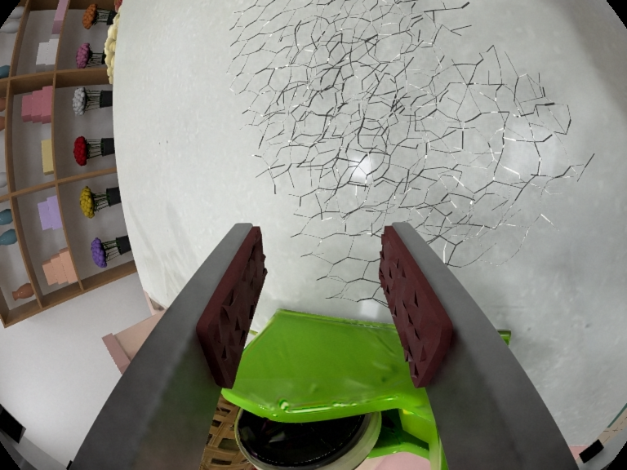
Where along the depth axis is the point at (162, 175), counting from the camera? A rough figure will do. 10 inches.
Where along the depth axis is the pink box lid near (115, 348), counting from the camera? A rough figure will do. 10 inches.
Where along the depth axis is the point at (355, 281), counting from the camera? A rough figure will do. 6 inches.
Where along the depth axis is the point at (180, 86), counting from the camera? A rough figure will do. 8 inches.
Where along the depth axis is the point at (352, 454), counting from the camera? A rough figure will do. 3 inches.
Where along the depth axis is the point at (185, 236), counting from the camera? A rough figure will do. 10 inches.
